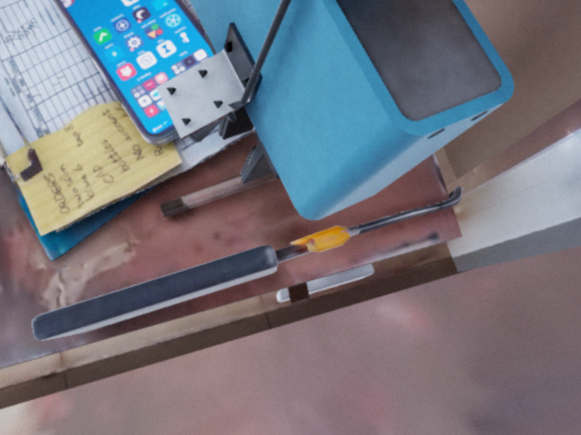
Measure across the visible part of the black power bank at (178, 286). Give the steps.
Real size ≈ 13.2 cm
Endpoints: (33, 332), (276, 256)
Size in the image = √((276 - 33)² + (332 - 256)²) = 255 px
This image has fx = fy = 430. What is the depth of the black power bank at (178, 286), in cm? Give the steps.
Distance = focal length · real size / size in the image = 430 · 13.2 / 255 = 22.3 cm
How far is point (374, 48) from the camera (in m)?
0.118
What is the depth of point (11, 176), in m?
0.295
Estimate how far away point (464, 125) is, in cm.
13.0
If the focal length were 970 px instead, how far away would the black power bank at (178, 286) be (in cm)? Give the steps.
Distance = focal length · real size / size in the image = 970 · 13.2 / 255 = 50.2 cm
